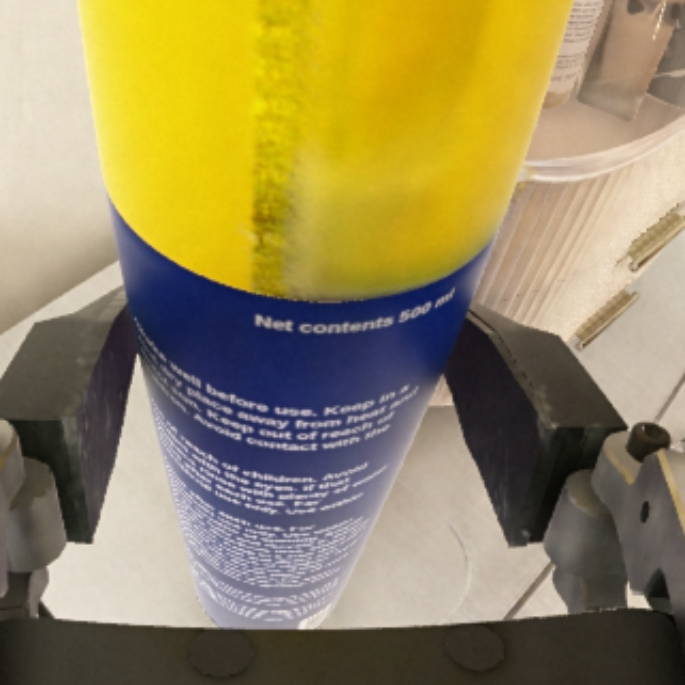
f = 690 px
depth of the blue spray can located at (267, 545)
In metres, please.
Approximately 0.142 metres.
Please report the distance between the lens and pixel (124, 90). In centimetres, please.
Approximately 6.2 centimetres.
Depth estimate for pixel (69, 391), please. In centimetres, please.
Approximately 7.9 centimetres.
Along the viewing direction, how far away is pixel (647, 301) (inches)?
Approximately 15.6 inches.
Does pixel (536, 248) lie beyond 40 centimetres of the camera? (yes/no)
No.
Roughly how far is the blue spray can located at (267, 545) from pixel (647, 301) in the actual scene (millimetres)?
Approximately 333 millimetres.
